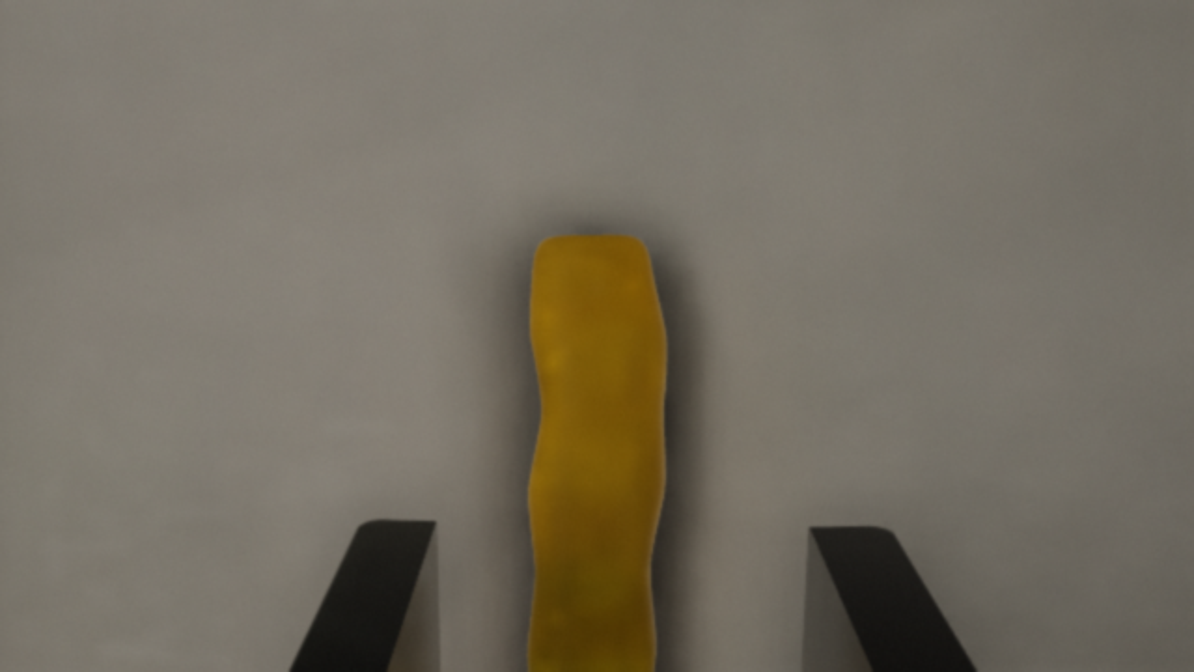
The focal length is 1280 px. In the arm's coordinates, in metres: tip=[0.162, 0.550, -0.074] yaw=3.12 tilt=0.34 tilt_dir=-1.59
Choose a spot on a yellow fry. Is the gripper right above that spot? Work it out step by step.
Yellow fry: at (590, 286)
Spot straight below the gripper: (621, 608)
Error right in the image ≈ -0.004 m
Error up in the image ≈ 0.033 m
Image right, in the arm's axes = (cos(yaw), sin(yaw)) = (cos(3.12), sin(3.12)) = (-1.000, 0.022)
Image up, in the arm's axes = (-sin(yaw), cos(yaw)) = (-0.022, -1.000)
Move = error right × image right + error up × image up = -0.004 × (-1.000, 0.022) + 0.033 × (-0.022, -1.000) = (0.003, -0.033) m
Target = tip + move = (0.162, 0.550) + (0.003, -0.033) = (0.165, 0.517) m
Distance to move = √(0.003² + (-0.033)²) = 0.033 m
Lined up (within 0.02 m)? 0.033 ≥ 0.02, so no
